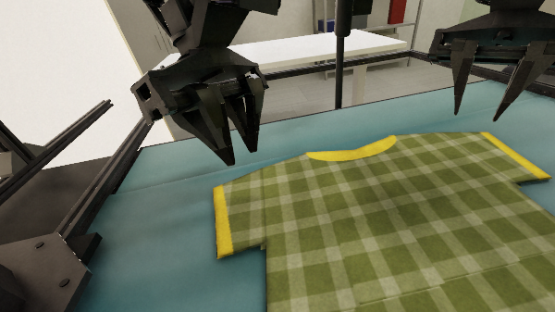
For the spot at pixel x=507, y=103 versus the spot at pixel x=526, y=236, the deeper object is the spot at pixel x=507, y=103.
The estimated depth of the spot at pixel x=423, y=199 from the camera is 248 millimeters.
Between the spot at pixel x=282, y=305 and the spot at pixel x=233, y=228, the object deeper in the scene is the spot at pixel x=233, y=228.
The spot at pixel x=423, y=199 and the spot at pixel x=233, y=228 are 228 millimeters apart.
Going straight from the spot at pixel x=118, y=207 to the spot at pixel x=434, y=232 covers 397 millimeters.
